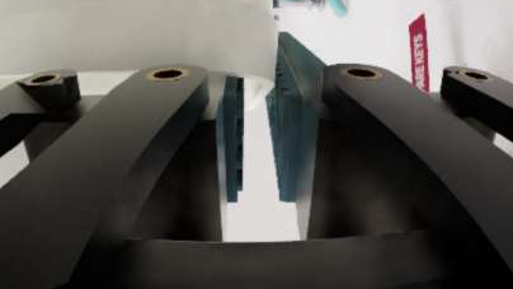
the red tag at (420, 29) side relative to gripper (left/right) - right
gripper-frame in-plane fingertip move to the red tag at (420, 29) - right by 0.233 m; down by 0.026 m
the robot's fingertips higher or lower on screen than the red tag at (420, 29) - lower
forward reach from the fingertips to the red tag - 0.313 m
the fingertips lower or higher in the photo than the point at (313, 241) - higher
